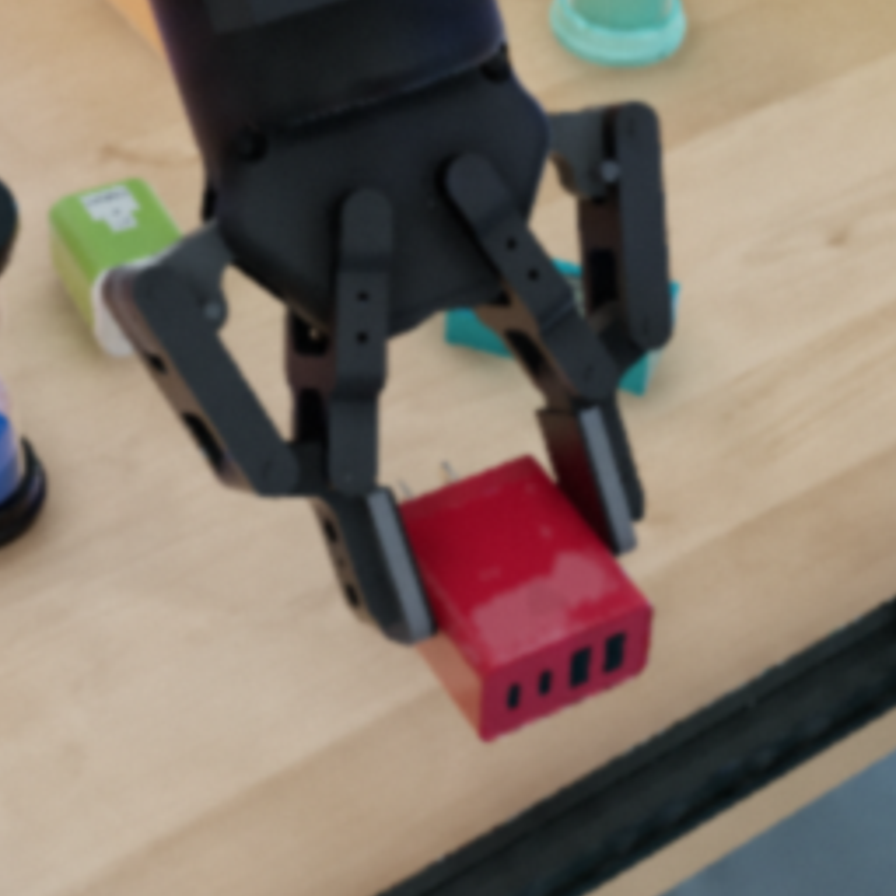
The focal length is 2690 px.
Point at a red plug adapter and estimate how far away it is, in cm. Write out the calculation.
Pixel: (498, 614)
Edge pixels: (466, 476), (569, 706)
Apparent span = √((569 - 466)² + (706 - 476)²) = 252 px
Real span ≈ 6.2 cm
Distance = focal length · real span / apparent span = 2690 · 6.2 / 252 = 66.2 cm
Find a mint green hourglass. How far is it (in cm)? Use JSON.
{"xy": [628, 19], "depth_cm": 89.6}
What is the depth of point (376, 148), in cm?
60.8
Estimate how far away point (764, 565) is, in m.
0.755
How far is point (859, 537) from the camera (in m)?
0.767
